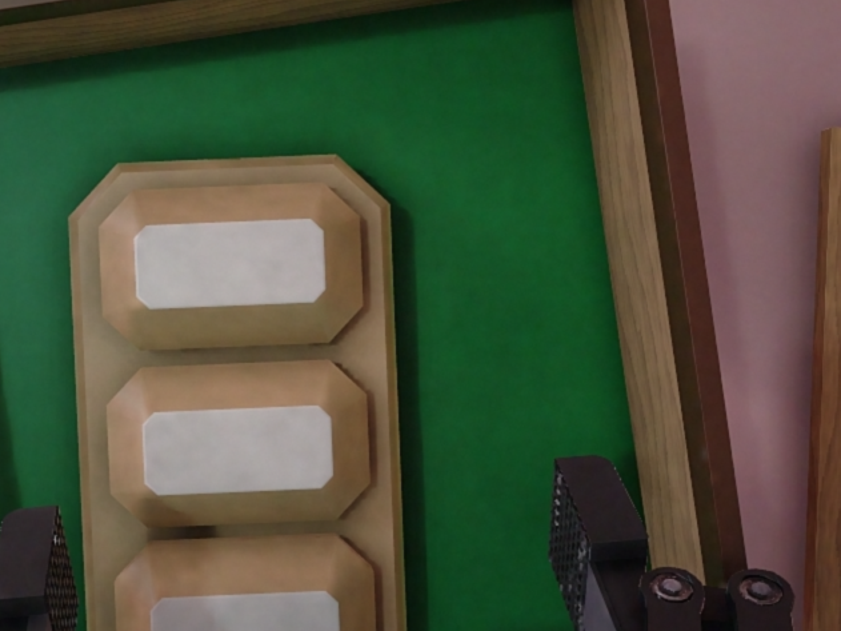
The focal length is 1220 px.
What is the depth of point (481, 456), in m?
0.226
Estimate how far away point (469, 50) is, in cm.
22.5
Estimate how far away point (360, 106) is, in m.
0.225
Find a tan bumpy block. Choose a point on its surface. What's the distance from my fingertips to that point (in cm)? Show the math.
Where the fingertips would meet: at (311, 541), depth ≈ 17.2 cm
Tan bumpy block: at (247, 439), depth ≈ 19.6 cm
Ahead = object depth - fingertip depth = 19.6 - 17.2 = 2.4 cm
Right of the fingertips ≈ -0.9 cm
Down from the fingertips ≈ -1.3 cm
Distance = sqrt(ahead^2 + right^2 + down^2) = sqrt(2.4^2 + (-0.9)^2 + (-1.3)^2) = 2.9 cm
